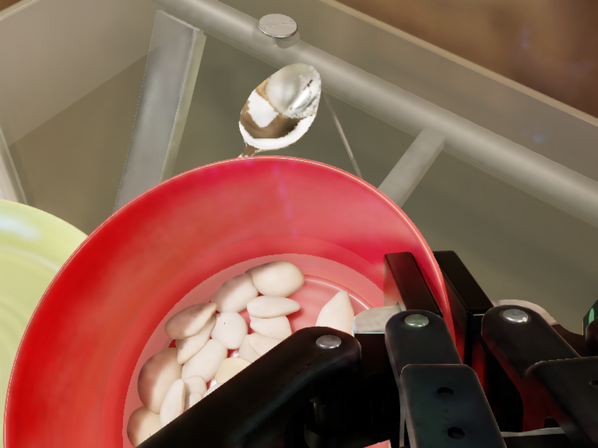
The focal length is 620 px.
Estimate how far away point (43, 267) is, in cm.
29.6
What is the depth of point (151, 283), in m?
0.207
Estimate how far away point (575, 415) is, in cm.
8.7
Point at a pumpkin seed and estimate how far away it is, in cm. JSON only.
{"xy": [193, 382], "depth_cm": 20.1}
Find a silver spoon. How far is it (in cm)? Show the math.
Location: (283, 100)
Edges: (242, 109), (316, 112)
Apparent span = sqrt((316 - 242)**2 + (112 - 109)**2) = 74 px
Physical span ~ 4.5 cm
Depth = focal length * physical span / apparent span = 620 * 4.5 / 74 = 37.7 cm
